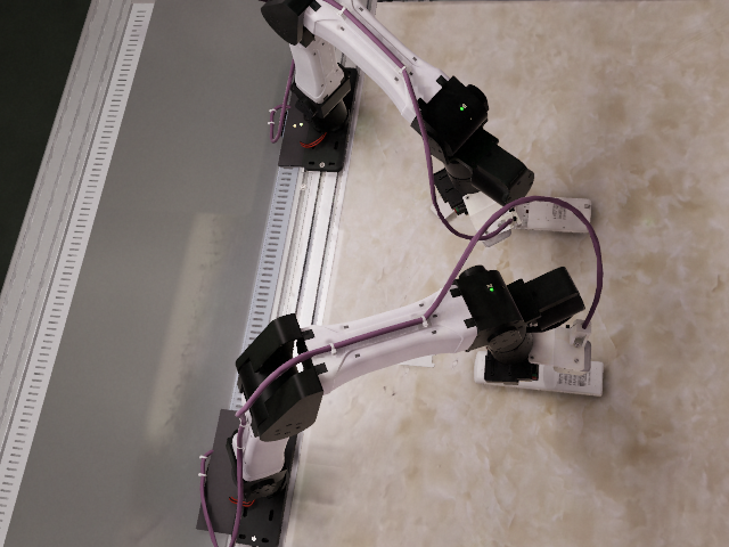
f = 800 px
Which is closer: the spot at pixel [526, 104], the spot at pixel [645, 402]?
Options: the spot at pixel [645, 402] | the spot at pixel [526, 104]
the spot at pixel [645, 402]
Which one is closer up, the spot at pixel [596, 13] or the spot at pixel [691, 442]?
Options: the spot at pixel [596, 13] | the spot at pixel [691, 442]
the spot at pixel [691, 442]
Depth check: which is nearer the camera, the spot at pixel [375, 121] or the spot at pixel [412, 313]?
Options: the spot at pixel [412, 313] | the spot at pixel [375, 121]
the spot at pixel [412, 313]
